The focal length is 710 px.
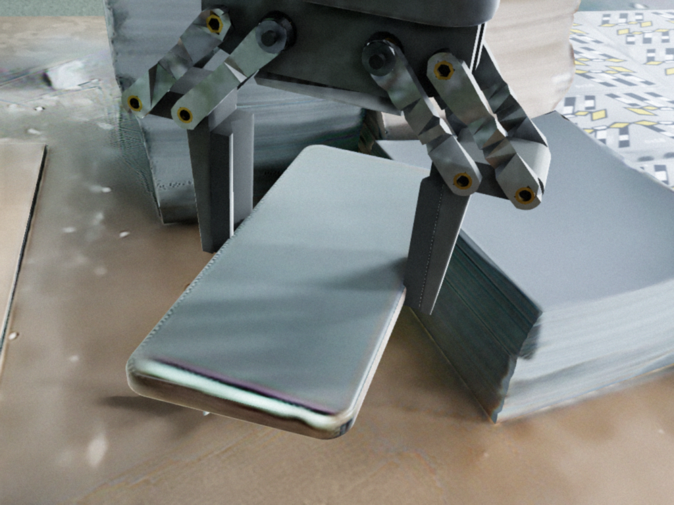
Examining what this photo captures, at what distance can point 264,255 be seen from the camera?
0.27 metres

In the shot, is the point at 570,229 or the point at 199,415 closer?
the point at 199,415

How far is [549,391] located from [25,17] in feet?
2.50

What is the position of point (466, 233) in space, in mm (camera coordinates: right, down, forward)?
(76, -11, 417)

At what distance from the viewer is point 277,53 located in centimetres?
22.4

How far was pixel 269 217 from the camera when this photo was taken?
0.29m

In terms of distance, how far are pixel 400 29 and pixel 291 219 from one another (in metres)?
0.10

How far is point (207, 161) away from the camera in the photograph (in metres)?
0.26

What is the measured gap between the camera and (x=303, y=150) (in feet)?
1.13

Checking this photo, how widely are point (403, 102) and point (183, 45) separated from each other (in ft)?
0.25

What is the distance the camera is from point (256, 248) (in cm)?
27.6

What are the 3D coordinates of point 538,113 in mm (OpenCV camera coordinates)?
(162, -112, 575)

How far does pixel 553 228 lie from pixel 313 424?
27.7 cm

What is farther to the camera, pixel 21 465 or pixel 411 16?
pixel 21 465

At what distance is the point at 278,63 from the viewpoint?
231 mm

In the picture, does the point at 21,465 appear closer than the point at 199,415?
Yes

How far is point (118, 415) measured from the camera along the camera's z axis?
39.4 cm
